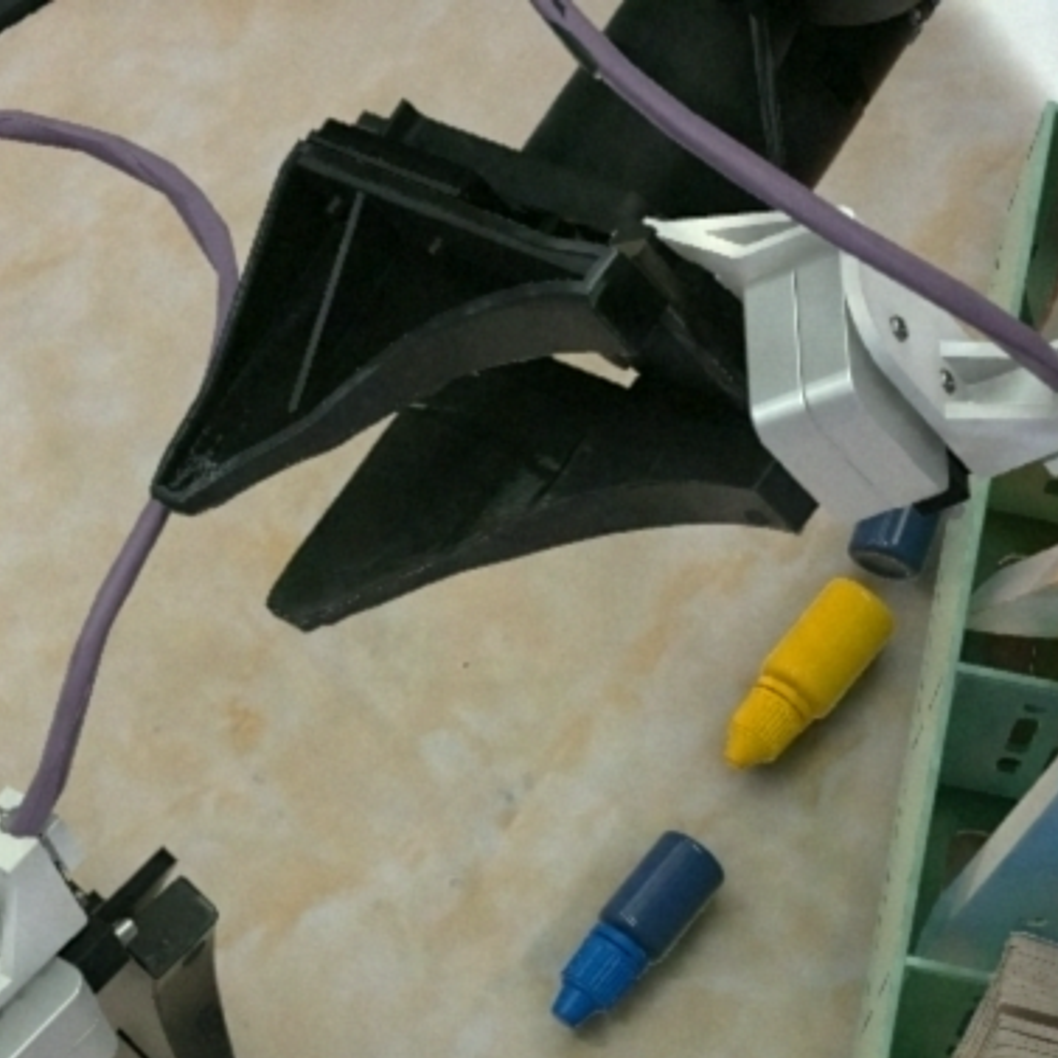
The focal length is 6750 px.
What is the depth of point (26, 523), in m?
1.829
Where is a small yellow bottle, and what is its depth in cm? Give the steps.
Location: (851, 621)
Edge pixels: (793, 690), (872, 594)
Size in pixels = √((872 - 793)² + (690 - 594)²) = 124 px
Actual size ≈ 3.4 cm
Distance from the camera = focal length · actual size / size in pixels = 6750 · 3.4 / 124 = 185.1 cm
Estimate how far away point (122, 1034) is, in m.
1.572
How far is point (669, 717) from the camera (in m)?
1.818
